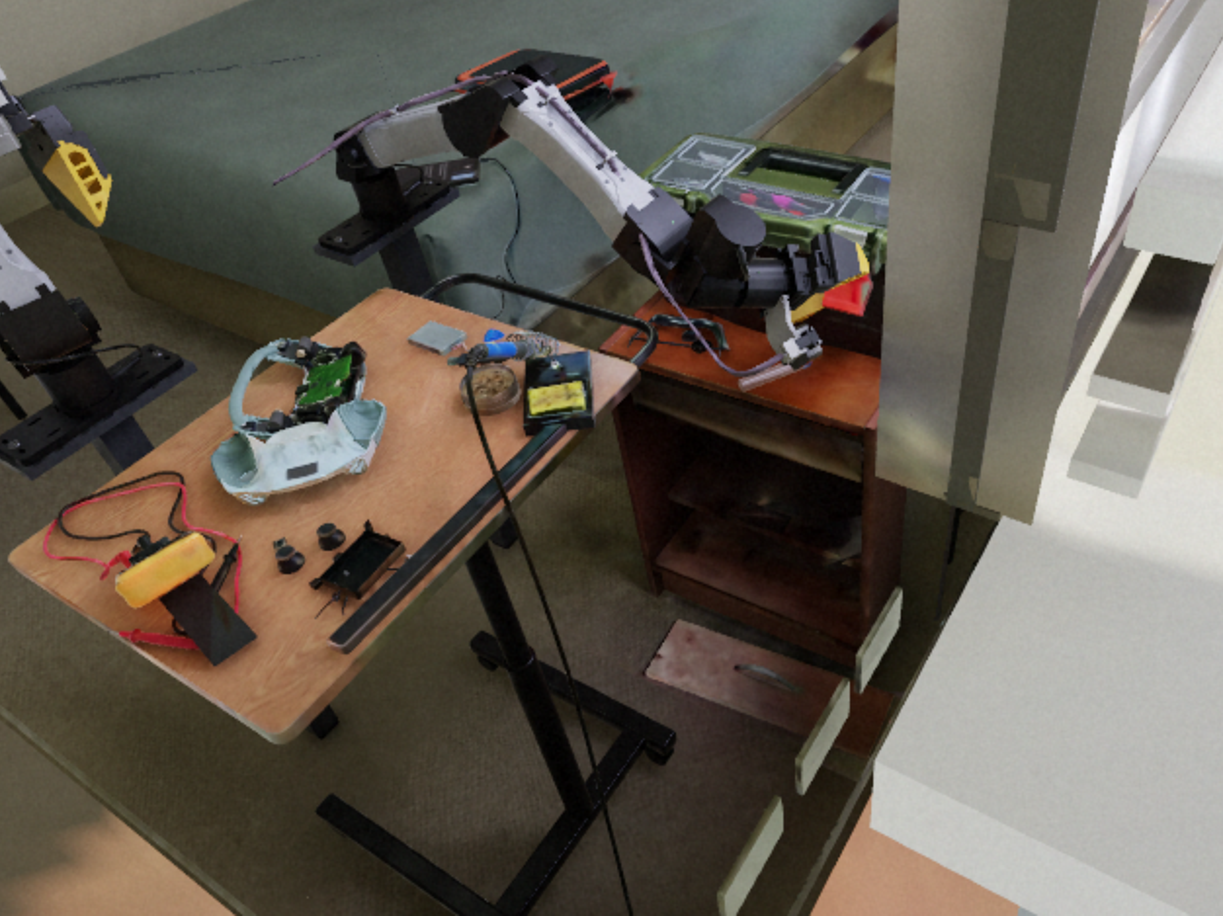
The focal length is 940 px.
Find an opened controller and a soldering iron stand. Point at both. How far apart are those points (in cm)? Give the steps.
Opened controller: at (346, 379), depth ≈ 105.3 cm
Soldering iron stand: at (544, 370), depth ≈ 103.1 cm
Gap across the image ≈ 22.6 cm
Depth gap = 105.3 - 103.1 = 2.2 cm
Total distance = √(gap across the image² + depth gap²) = √(22.6² + 2.2²) = 22.7 cm
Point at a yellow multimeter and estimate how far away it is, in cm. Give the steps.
Position in the image: (168, 563)
Edge pixels: (148, 546), (224, 659)
Size in pixels = √((224 - 148)² + (659 - 546)²) = 136 px
True size ≈ 11.9 cm
Depth = focal length · true size / size in pixels = 940 · 11.9 / 136 = 82.2 cm
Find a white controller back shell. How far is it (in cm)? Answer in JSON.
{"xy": [274, 458], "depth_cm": 95.2}
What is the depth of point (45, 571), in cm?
90.0
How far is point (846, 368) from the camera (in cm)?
123.3
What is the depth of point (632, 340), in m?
1.292
